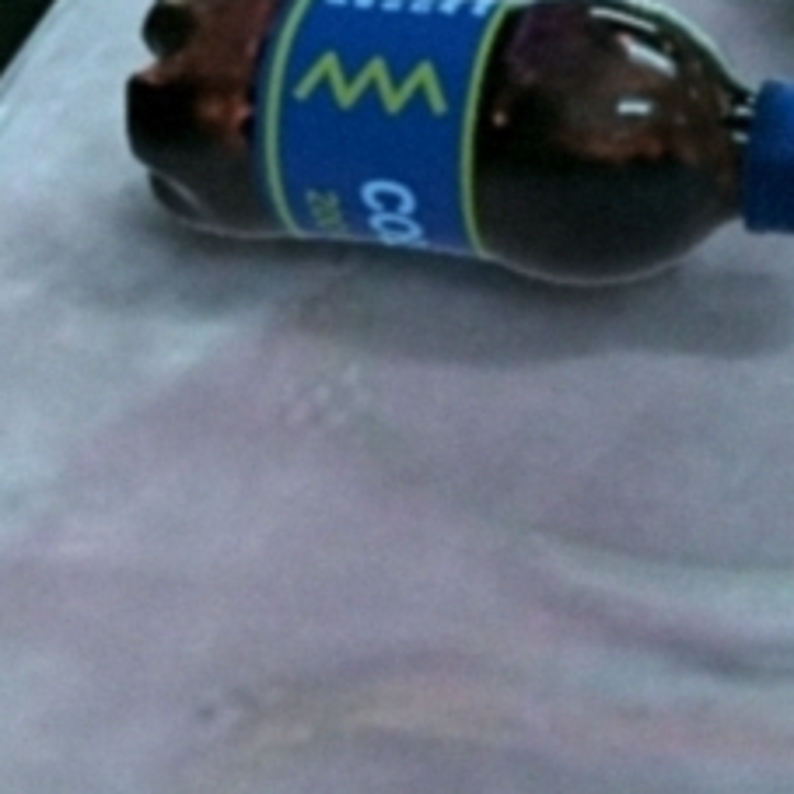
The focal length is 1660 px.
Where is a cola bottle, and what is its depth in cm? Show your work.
Location: (599, 120)
Opposite edges: (136, 73), (744, 157)
Size in pixels = √((744 - 136)² + (157 - 73)²) = 614 px
Physical size ≈ 12.1 cm
Depth = focal length · physical size / size in pixels = 1660 · 12.1 / 614 = 32.7 cm
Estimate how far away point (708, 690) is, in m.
0.245
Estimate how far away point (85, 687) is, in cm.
25.4
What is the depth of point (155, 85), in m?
0.334
